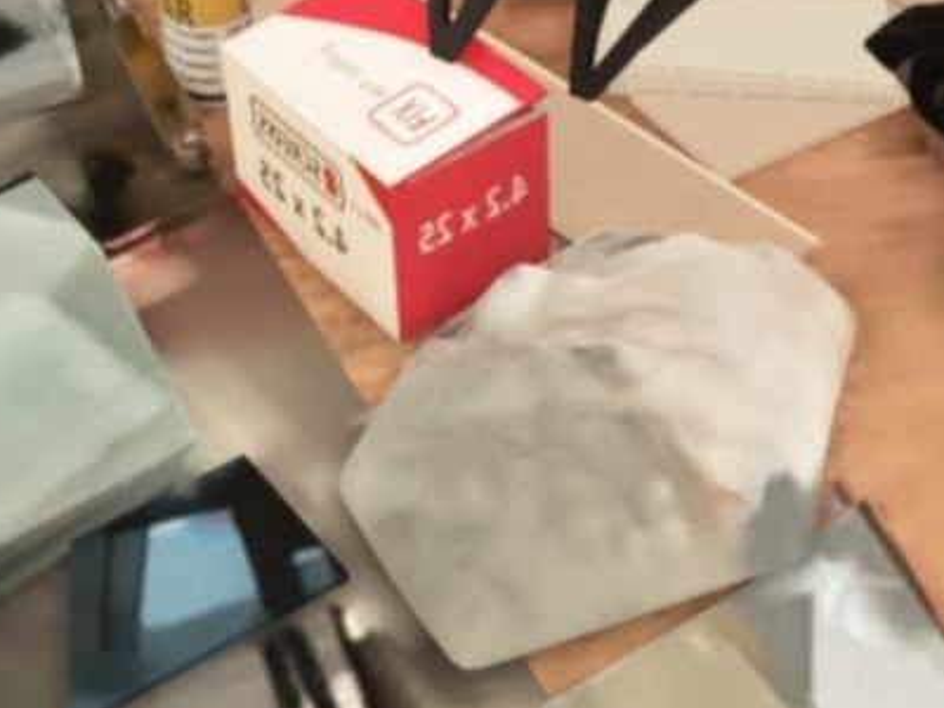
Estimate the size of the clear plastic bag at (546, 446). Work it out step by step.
Real size: about 22.2 cm
Opposite edges: (351, 513), (851, 344)
Size in the image = sqrt((851 - 351)^2 + (513 - 344)^2) = 528 px
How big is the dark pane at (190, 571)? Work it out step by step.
Real size: about 10.3 cm
Opposite edges: (68, 639), (297, 512)
Size in the image = sqrt((297 - 68)^2 + (639 - 512)^2) = 262 px
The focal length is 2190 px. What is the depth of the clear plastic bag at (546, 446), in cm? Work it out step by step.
Depth = focal length * real size / size in the image = 2190 * 22.2 / 528 = 92.1 cm
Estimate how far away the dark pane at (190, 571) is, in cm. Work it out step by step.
Depth = focal length * real size / size in the image = 2190 * 10.3 / 262 = 86.1 cm
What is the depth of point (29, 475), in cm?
87.3
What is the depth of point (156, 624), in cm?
82.3
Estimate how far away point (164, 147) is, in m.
1.067
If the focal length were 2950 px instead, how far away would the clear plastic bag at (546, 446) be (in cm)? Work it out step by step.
Depth = focal length * real size / size in the image = 2950 * 22.2 / 528 = 124.0 cm
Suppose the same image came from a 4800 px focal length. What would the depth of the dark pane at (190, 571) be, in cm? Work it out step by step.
Depth = focal length * real size / size in the image = 4800 * 10.3 / 262 = 188.7 cm
